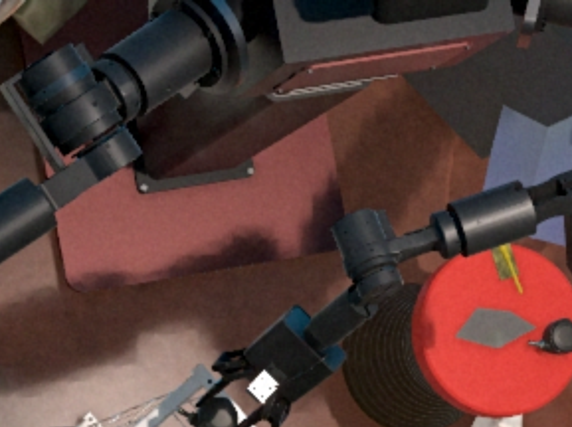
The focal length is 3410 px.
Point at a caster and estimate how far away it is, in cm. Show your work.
Position in the image: (216, 418)
Edge pixels: (191, 424), (237, 411)
Size in the image = sqrt((237 - 191)^2 + (424 - 411)^2) = 48 px
Real size: about 6.3 cm
Depth = focal length * real size / size in the image = 3410 * 6.3 / 48 = 447.6 cm
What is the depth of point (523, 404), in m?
5.099
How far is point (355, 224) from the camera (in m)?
4.228
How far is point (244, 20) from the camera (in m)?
4.363
